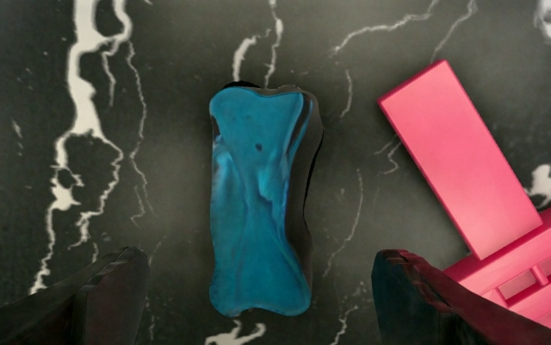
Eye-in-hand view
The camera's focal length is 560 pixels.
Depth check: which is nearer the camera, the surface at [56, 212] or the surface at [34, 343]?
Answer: The surface at [34, 343]
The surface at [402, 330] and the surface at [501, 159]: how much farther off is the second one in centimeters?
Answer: 6.3 cm
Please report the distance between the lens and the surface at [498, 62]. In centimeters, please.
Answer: 18.6 cm
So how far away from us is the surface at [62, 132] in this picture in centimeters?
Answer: 19.6 cm
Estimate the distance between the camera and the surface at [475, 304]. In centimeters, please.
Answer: 10.0 cm
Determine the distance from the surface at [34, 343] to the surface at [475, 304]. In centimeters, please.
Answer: 7.6 cm
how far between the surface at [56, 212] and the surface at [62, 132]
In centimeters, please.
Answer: 3.0 cm
